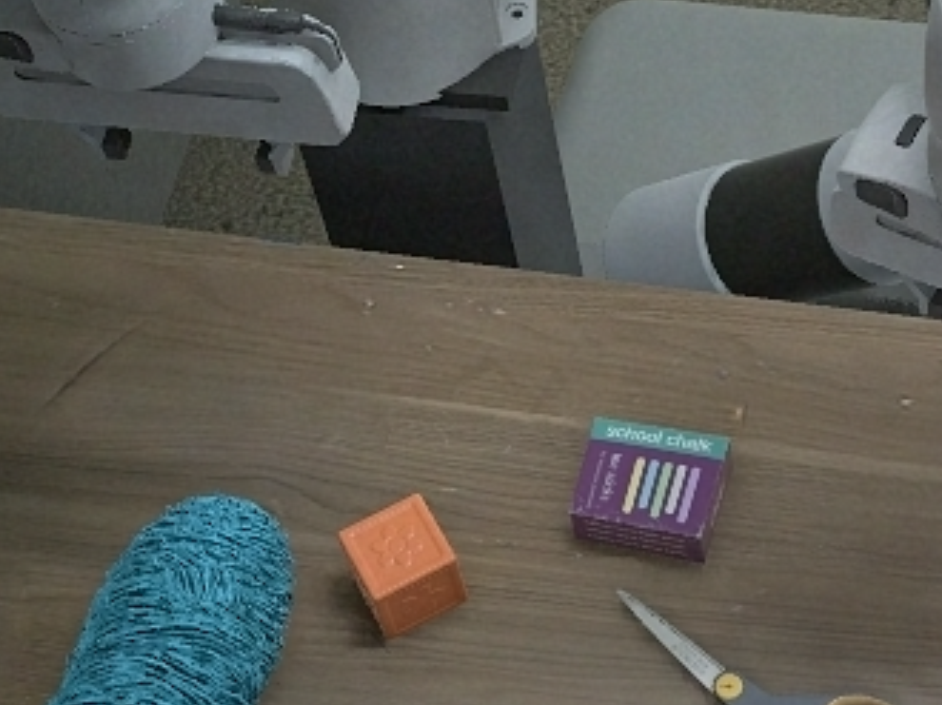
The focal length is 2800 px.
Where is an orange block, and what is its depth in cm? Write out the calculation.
Pixel: (406, 558)
Edge pixels: (376, 513), (431, 618)
Size in the image = √((431 − 376)² + (618 − 513)²) = 119 px
Actual size ≈ 7.3 cm
Depth = focal length × actual size ÷ size in the image = 2800 × 7.3 ÷ 119 = 171.8 cm
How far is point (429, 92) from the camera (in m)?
1.897
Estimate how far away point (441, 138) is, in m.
1.927
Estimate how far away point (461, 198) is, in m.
1.985
